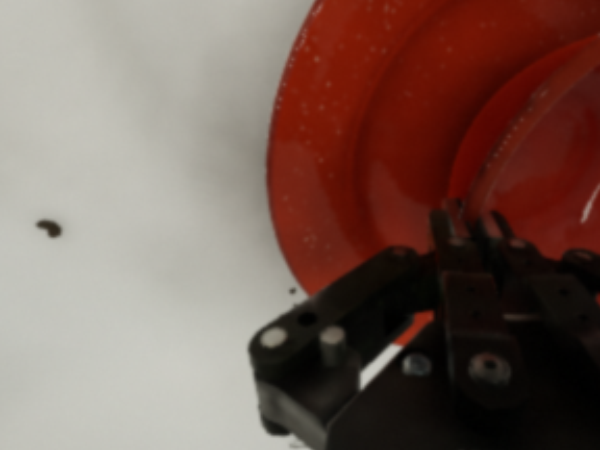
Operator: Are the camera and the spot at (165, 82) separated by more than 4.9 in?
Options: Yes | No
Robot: Yes
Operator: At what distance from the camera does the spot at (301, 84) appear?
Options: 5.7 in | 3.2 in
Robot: 5.7 in
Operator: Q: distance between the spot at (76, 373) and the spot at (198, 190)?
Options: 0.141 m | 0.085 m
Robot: 0.141 m
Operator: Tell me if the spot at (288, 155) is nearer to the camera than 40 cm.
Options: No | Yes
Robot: Yes
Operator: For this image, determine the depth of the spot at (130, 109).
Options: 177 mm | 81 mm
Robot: 177 mm
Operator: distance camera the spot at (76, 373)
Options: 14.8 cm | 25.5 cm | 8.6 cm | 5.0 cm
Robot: 25.5 cm
